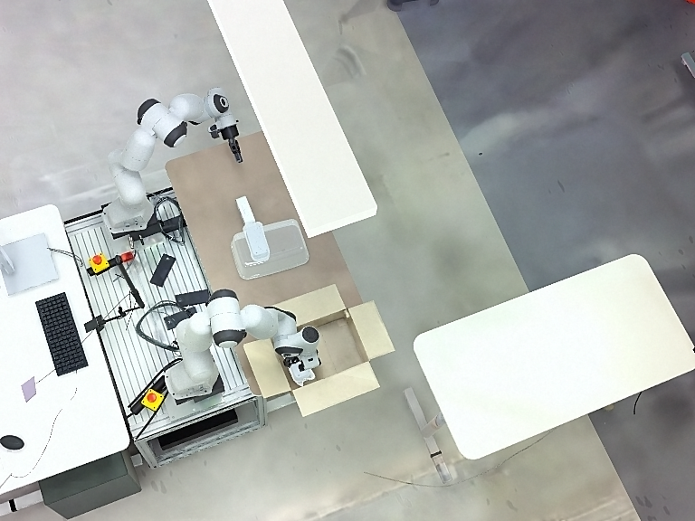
Give me the depth of the translucent white plastic bin located at 290,235. Report lengths in metres. Leave out the unit.
4.24

depth from camera for the keyboard located at 61,333
Report lengths in metres. Leave out the unit.
4.17

depth from camera for the monitor located at 27,259
Report lengths in metres. Leave out the unit.
4.30

What is the distance between the camera and point 307,349 in metres? Leave out the unit.
3.81

Can you tell how far point 374,260 is from the camera in metres? Leave out the unit.
5.31

